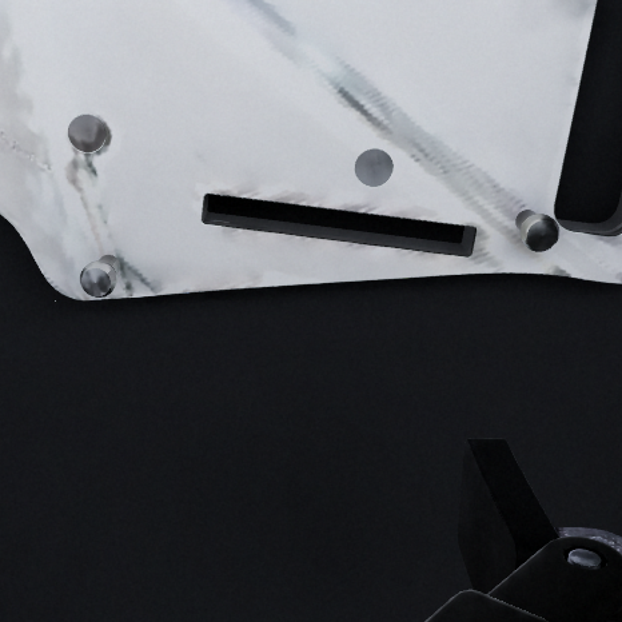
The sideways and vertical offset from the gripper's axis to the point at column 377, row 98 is 4.9 cm right and 4.4 cm up.
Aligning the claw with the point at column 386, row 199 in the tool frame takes 5.3 cm right and 1.0 cm up.
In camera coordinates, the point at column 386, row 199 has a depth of 35.4 cm.
